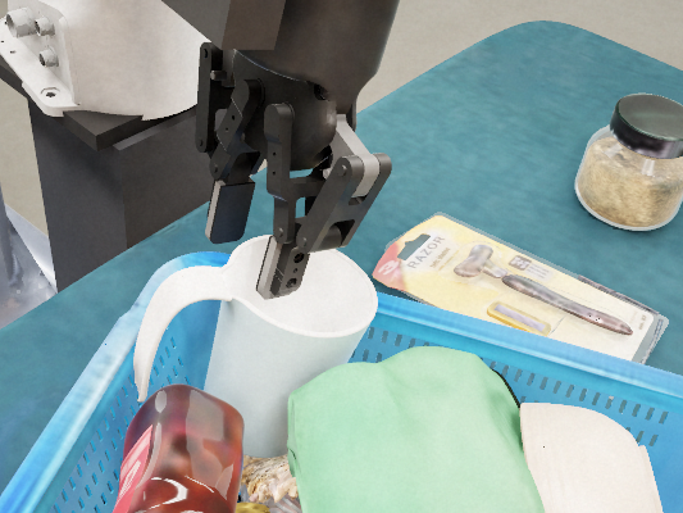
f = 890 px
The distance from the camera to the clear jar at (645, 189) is 0.70 m.
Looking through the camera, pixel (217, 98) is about 0.48 m away.
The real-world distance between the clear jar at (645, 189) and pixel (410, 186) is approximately 0.19 m.
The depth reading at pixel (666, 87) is 0.93 m.
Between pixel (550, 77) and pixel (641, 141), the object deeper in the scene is pixel (550, 77).
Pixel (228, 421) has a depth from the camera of 0.45 m.
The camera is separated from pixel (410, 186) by 0.76 m.
